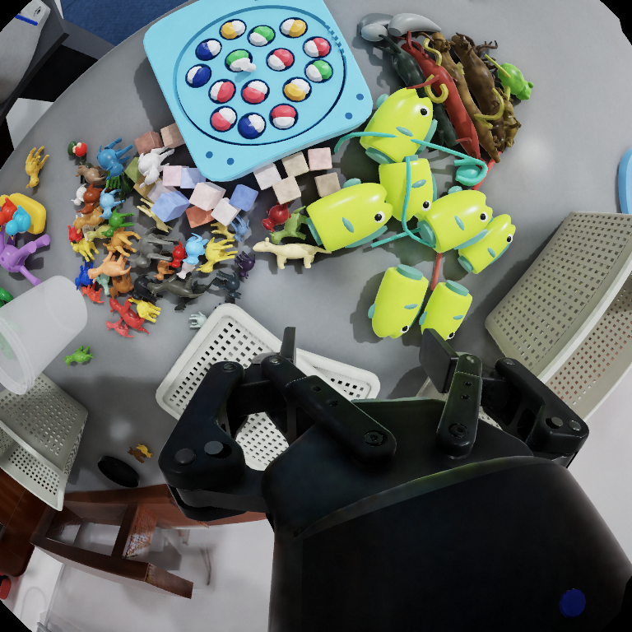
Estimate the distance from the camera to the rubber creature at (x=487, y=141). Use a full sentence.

The depth of the rubber creature at (x=487, y=141) is 0.222 meters.

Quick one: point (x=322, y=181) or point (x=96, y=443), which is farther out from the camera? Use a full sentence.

Comparing how far point (x=96, y=443) and point (x=322, y=181) are from the camera, the farther is point (x=96, y=443).

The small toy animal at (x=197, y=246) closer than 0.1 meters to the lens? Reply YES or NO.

NO

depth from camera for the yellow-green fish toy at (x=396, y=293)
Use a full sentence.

The distance from the camera to the yellow-green fish toy at (x=396, y=293) is 0.271 meters.

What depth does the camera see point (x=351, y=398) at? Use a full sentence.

The range from the camera to point (x=351, y=398) is 0.328 meters.

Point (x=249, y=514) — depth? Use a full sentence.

Point (x=249, y=514) sits 0.468 meters from the camera.

